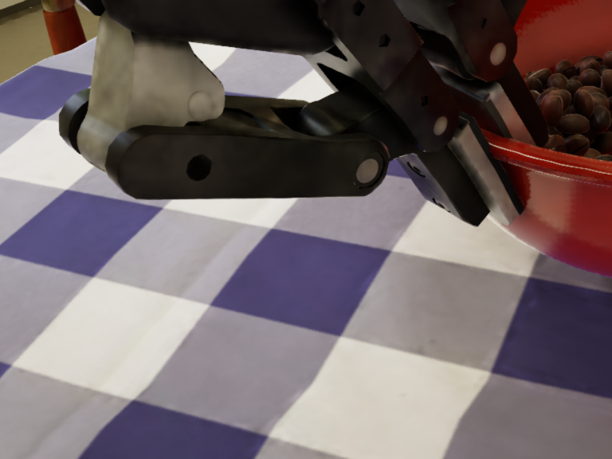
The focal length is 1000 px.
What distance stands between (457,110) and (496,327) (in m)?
0.091

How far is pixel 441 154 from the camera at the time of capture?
0.213 meters

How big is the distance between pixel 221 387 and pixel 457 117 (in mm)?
107

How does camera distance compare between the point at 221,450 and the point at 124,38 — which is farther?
the point at 221,450

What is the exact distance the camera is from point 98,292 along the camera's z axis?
31.3 centimetres

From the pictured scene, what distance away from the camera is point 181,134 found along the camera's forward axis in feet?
0.547

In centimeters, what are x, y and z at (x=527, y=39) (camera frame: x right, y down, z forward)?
(7.2, -6.2, 32.3)

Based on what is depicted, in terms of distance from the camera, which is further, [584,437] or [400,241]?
[400,241]

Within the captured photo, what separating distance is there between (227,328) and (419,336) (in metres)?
0.056

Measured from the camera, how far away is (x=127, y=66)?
6.40 inches

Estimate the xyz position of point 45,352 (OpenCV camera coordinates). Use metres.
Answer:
(-0.075, 0.036, 0.293)

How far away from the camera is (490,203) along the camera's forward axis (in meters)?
0.228

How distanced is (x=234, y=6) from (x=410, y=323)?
0.458ft

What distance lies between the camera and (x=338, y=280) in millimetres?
302

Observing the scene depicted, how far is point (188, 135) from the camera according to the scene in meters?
0.167

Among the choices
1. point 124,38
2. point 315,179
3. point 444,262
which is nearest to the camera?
point 124,38

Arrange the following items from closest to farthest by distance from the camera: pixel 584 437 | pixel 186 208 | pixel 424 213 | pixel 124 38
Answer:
pixel 124 38
pixel 584 437
pixel 424 213
pixel 186 208

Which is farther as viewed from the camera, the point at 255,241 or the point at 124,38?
the point at 255,241

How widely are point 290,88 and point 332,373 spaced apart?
0.172m

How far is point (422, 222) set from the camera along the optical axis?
0.321m

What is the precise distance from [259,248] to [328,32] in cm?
15.4

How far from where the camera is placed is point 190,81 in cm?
16.9

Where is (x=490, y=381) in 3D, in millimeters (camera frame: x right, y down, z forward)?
(48, 39, 259)
